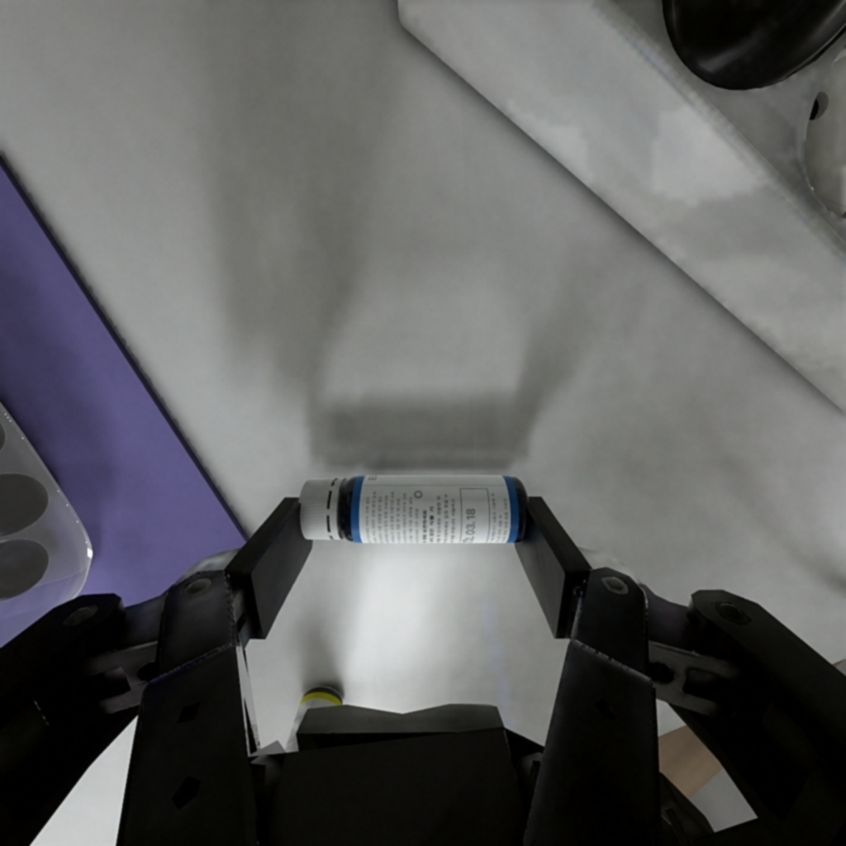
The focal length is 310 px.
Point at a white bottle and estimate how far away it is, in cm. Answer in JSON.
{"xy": [425, 511], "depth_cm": 10.2}
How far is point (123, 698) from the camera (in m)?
0.062
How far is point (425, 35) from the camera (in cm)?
8.6
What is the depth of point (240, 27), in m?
0.090
